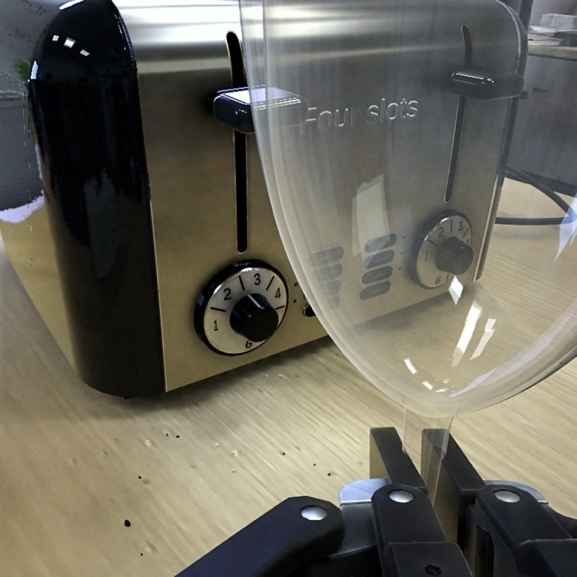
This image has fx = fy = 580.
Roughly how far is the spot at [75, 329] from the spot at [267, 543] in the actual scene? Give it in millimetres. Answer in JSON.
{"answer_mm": 200}

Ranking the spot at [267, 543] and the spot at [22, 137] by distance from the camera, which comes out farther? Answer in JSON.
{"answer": "spot at [22, 137]"}

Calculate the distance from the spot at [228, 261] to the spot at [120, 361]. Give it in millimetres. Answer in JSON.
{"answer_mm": 68}

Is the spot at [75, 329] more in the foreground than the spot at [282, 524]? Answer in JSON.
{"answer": false}

